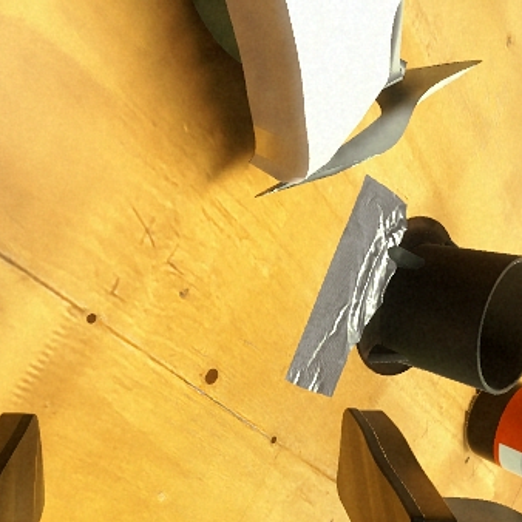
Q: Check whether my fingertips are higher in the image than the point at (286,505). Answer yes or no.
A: yes
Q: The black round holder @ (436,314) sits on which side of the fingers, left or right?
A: right
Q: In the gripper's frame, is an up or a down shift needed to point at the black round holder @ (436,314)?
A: down
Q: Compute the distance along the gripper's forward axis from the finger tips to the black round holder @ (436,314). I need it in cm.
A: about 18.9cm
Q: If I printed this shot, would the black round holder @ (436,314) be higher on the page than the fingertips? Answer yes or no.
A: yes
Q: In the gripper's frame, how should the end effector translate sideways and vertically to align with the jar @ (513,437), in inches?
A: right 9.7in; down 6.6in
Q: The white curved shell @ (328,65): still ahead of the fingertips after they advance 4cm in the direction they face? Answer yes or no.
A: yes
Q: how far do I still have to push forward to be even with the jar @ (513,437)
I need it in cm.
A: about 27.3cm
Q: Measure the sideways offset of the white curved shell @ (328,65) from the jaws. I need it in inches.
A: right 1.6in
